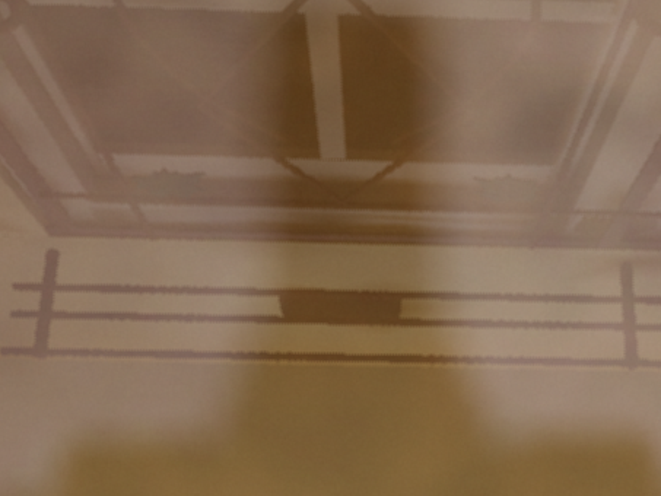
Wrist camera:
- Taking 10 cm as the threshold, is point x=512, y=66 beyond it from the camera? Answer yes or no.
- yes
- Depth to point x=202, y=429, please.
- Looks like 18.3 cm.
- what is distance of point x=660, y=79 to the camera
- 19.9 cm from the camera.
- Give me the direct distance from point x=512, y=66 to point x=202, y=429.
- About 7.8 cm apart.
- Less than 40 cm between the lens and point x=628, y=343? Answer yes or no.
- yes
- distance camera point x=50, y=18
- About 20.5 cm from the camera.
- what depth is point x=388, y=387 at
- Roughly 18.4 cm.
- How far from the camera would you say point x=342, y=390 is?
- Roughly 18.4 cm from the viewpoint.
